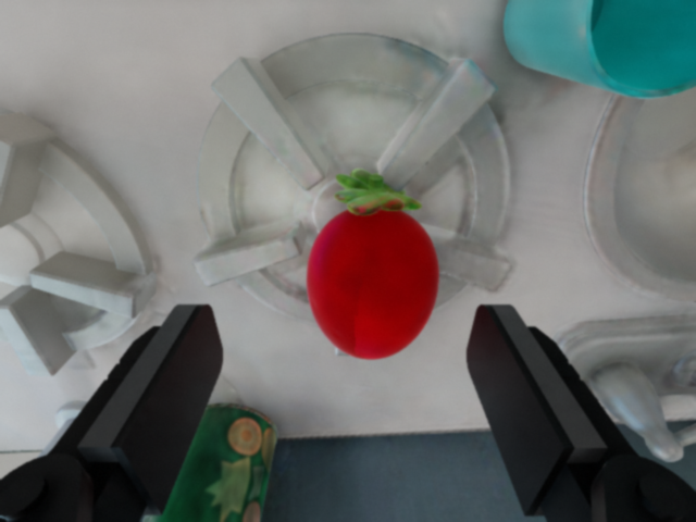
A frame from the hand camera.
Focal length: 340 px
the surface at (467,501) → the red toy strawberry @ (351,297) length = 20.9 centimeters.
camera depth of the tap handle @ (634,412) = 16.8 centimeters.
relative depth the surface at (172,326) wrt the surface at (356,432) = -16.3 centimeters.
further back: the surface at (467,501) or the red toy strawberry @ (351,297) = The surface at (467,501).
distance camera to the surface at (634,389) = 17.2 centimeters.
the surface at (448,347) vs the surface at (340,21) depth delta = 7.8 centimeters.
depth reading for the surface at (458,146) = 13.6 centimeters.
